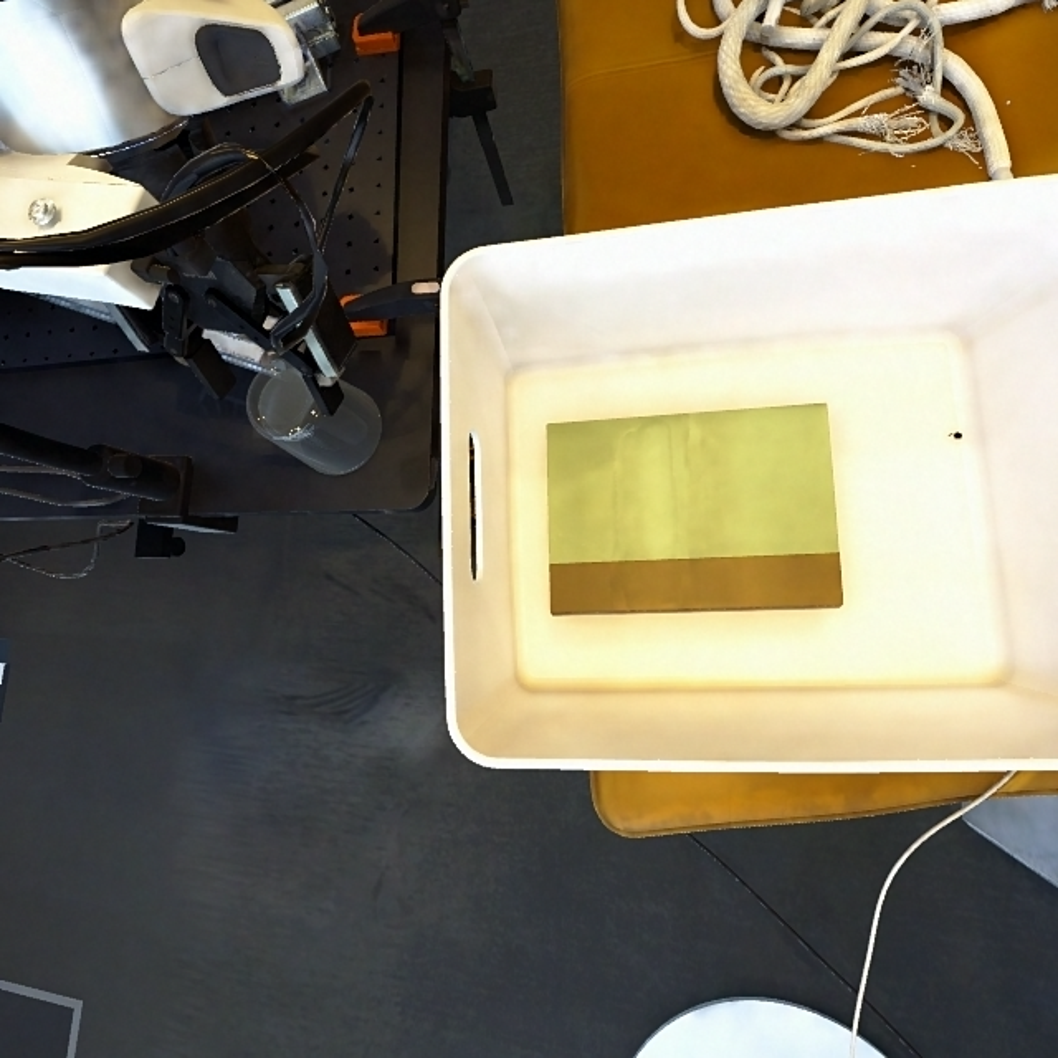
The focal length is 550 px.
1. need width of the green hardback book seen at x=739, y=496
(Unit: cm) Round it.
I'd estimate 20 cm.
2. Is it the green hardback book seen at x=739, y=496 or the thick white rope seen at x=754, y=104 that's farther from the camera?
The thick white rope is further away.
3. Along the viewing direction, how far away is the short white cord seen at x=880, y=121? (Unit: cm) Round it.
46 cm or so.
